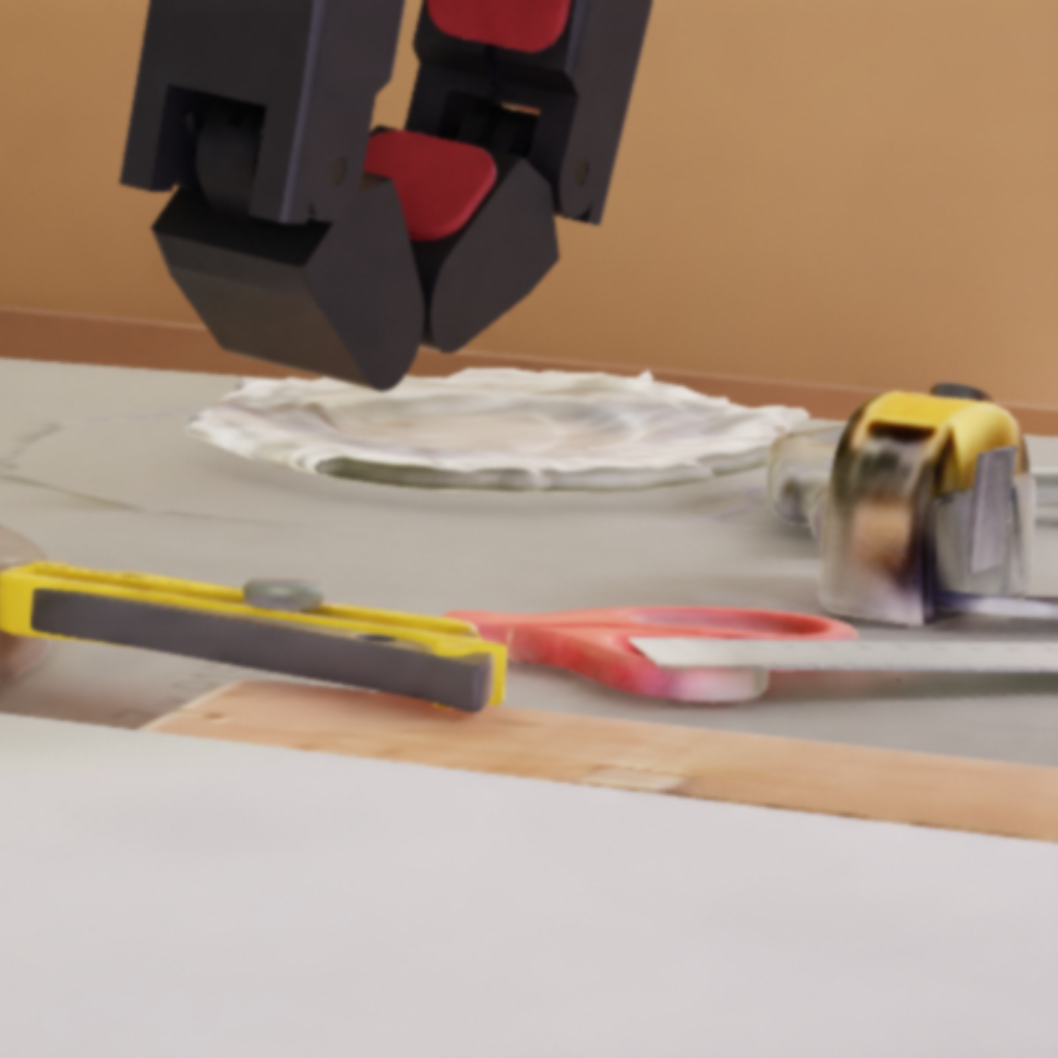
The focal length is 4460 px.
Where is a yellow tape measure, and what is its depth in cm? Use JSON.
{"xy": [902, 543], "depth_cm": 118.6}
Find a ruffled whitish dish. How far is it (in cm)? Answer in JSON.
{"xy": [316, 435], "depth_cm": 139.9}
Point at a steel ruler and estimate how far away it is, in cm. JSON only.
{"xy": [913, 657], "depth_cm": 111.8}
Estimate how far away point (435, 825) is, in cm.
89.6
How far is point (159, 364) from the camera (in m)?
2.46
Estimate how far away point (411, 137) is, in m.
0.98
